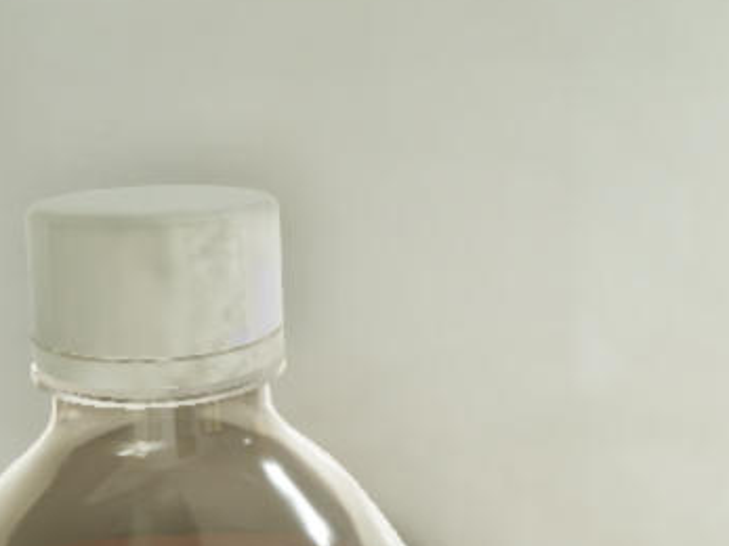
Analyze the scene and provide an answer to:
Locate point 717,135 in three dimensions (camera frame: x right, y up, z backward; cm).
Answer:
(5.8, 2.3, -16.3)

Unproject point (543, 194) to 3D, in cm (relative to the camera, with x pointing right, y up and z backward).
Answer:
(3.0, 1.4, -16.6)

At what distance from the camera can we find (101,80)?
0.163 meters

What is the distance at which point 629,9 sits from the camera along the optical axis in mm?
159

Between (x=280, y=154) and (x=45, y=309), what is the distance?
2.58 inches

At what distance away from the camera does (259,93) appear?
16.3 centimetres

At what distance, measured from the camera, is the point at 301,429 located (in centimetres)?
17.5

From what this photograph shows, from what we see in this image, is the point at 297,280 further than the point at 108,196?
Yes

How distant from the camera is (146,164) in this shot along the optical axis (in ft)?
0.544

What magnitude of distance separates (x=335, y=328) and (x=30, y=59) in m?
0.073

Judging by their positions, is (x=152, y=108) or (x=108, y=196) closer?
(x=108, y=196)

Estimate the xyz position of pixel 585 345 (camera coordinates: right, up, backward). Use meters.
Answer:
(0.038, -0.013, -0.171)

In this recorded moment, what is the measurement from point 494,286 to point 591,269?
0.017 meters

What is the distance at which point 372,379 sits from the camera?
0.568ft

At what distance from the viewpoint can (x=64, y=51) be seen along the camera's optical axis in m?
0.162

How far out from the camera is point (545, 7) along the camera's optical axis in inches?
6.26

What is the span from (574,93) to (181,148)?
68 mm

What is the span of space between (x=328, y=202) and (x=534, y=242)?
1.43 inches

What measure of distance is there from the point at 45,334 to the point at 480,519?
98mm

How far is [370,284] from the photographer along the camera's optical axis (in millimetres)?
169

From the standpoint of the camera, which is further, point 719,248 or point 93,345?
point 719,248
